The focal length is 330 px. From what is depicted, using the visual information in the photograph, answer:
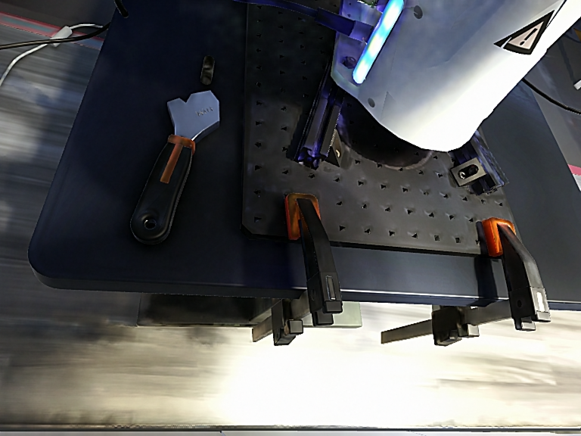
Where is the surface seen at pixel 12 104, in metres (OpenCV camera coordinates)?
(-0.897, -0.367, 1.062)

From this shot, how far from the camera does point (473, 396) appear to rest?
111.0cm

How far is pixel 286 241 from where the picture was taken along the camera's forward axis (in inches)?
11.00

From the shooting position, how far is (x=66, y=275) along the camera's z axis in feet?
0.730

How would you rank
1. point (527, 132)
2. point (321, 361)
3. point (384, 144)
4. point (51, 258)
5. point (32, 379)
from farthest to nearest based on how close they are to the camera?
point (321, 361) > point (32, 379) > point (527, 132) > point (384, 144) > point (51, 258)

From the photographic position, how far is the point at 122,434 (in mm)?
652

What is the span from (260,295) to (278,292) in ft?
0.047

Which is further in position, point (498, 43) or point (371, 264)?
point (371, 264)

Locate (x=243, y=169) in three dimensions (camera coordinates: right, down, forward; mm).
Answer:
(-41, -43, 288)

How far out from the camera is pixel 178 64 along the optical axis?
1.099 feet

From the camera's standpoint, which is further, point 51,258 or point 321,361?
point 321,361

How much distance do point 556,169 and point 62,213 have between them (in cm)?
57.9

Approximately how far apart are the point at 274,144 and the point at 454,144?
0.172 m

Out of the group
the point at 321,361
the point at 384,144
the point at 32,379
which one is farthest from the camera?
the point at 321,361

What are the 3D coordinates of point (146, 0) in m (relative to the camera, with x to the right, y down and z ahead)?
(-0.159, -0.240, 0.363)

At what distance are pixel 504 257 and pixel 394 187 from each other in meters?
0.125

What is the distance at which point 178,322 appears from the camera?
0.838 m

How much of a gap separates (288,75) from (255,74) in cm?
3.8

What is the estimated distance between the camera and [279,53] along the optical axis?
36.7 centimetres

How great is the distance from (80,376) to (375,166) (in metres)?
0.891

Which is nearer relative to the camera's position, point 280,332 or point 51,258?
point 51,258

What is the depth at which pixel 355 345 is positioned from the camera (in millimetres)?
1062

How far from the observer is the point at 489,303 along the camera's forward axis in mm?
327
